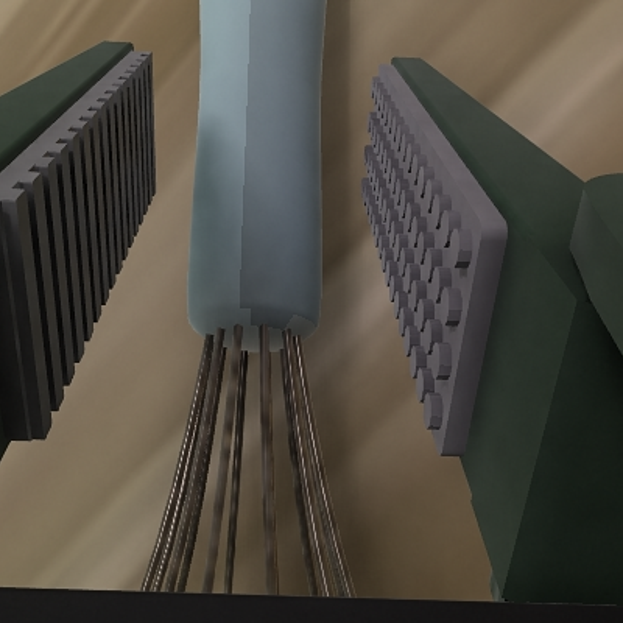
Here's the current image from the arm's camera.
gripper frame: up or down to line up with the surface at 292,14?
up
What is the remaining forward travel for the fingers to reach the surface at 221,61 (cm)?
about 1.7 centimeters
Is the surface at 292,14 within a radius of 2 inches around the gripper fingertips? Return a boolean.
true
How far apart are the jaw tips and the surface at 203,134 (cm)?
about 1.5 centimeters
